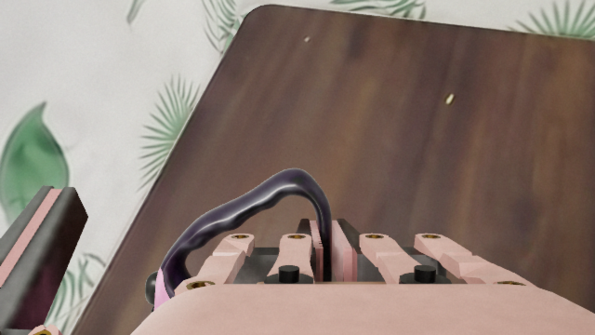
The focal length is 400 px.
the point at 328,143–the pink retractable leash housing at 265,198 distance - 23.8 centimeters
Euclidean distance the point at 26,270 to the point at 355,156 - 30.1 centimeters
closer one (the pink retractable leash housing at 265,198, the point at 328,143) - the pink retractable leash housing at 265,198
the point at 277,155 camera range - 41.3 centimeters
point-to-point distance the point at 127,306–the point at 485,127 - 37.2 centimeters
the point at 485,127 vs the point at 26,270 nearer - the point at 26,270
